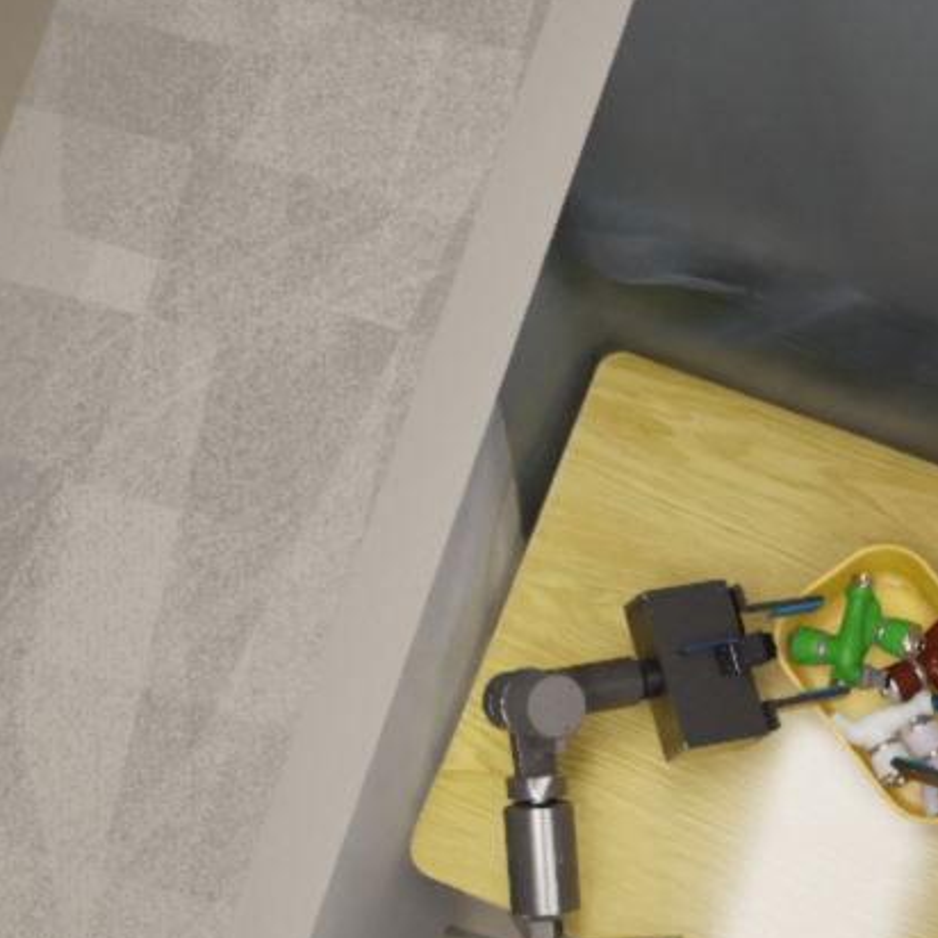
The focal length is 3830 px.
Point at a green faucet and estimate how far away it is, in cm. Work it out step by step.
Position in the image: (829, 645)
Opposite edges: (785, 646), (864, 632)
Span in pixels = sqrt((864 - 785)**2 + (646 - 632)**2) = 80 px
Physical span ~ 7.1 cm
Depth = focal length * physical span / span in pixels = 3830 * 7.1 / 80 = 339.9 cm
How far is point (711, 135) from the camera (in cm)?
282.8
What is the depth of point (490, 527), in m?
3.353
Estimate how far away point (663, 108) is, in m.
2.800
